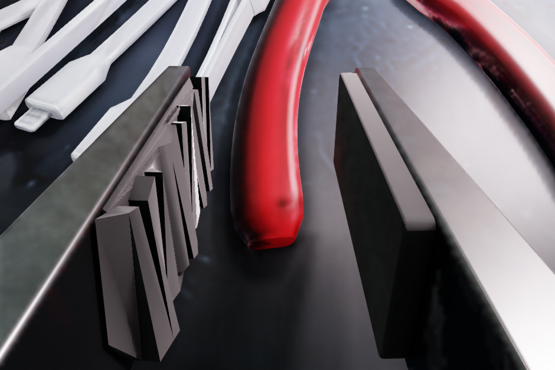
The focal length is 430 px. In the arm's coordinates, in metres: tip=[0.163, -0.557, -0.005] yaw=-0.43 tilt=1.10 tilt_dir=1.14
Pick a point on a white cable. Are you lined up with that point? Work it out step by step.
White cable: pixel (77, 29)
Going straight down, the gripper lands at: (274, 160)
Gap right in the picture ≈ -0.052 m
Gap up in the picture ≈ 0.041 m
Picture right, in the arm's axes = (cos(yaw), sin(yaw)) = (cos(-0.43), sin(-0.43)) = (0.909, -0.417)
Picture up, in the arm's axes = (-sin(yaw), cos(yaw)) = (0.417, 0.909)
Move = gap right · picture right + gap up · picture up = -0.052 · (0.909, -0.417) + 0.041 · (0.417, 0.909) = (-0.030, 0.059) m
Target = tip + move = (0.163, -0.557) + (-0.030, 0.059) = (0.133, -0.498) m
Distance to move = √((-0.030)² + 0.059²) = 0.066 m
Lined up (within 0.02 m)? 0.066 ≥ 0.02, so no
